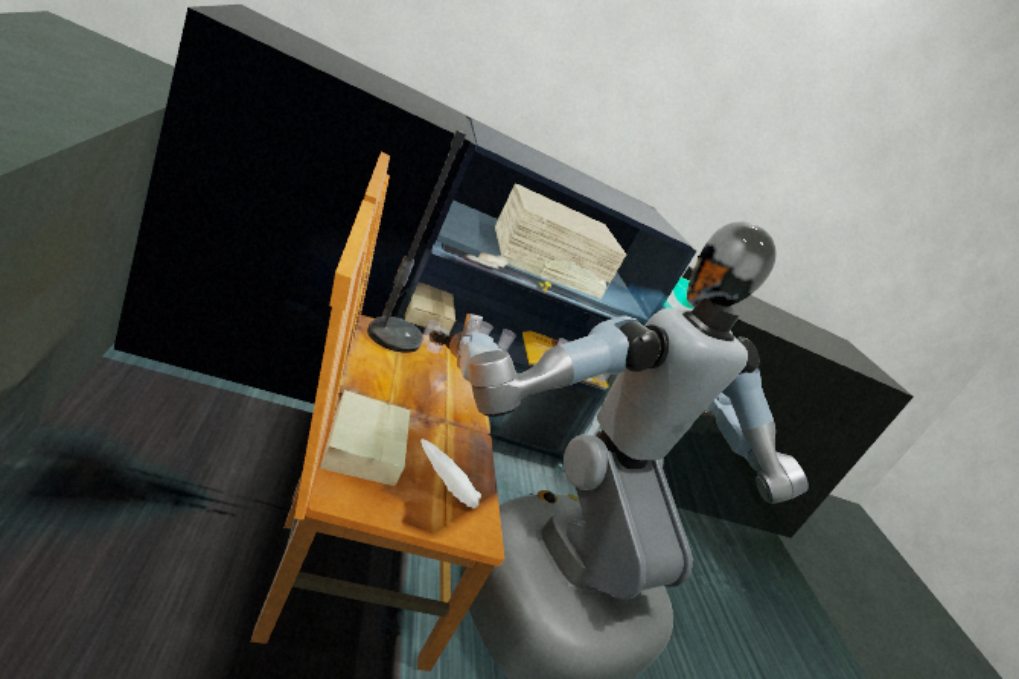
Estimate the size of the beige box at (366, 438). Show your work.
Actual size ~ 16.9 cm
Edges: (330, 428), (406, 449)
Size in the image = sqrt((406 - 330)**2 + (449 - 428)**2) = 79 px
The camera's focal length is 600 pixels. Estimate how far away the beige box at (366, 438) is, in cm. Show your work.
Depth = focal length * actual size / size in the image = 600 * 16.9 / 79 = 128.4 cm
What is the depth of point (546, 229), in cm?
193.1
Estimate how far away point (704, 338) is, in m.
1.381
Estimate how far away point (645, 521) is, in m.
1.511
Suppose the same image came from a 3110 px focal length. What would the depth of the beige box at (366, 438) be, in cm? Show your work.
Depth = focal length * actual size / size in the image = 3110 * 16.9 / 79 = 665.3 cm
